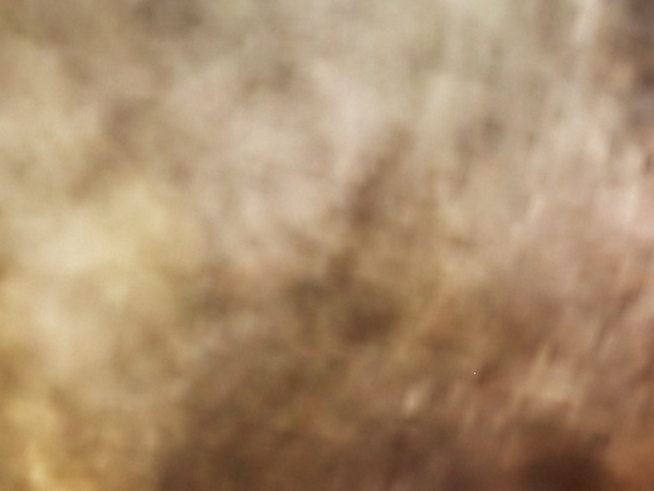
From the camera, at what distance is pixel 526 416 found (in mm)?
108

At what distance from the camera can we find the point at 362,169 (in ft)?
0.314

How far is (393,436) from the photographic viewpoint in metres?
0.105

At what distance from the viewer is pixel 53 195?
106mm

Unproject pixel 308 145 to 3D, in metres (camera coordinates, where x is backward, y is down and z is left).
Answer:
(-0.097, -0.009, 0.002)

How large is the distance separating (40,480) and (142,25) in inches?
1.74

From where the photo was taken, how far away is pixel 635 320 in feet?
0.350

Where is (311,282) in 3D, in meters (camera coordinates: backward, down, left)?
(-0.100, 0.003, 0.001)

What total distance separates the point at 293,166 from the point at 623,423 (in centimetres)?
4.2

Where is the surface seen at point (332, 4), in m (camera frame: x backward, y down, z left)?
(-0.093, -0.020, 0.000)

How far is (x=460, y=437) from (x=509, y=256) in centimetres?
2.0

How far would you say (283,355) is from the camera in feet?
0.335

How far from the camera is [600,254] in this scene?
0.336 feet

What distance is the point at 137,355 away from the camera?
0.344ft

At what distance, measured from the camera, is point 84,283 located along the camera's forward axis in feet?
0.352
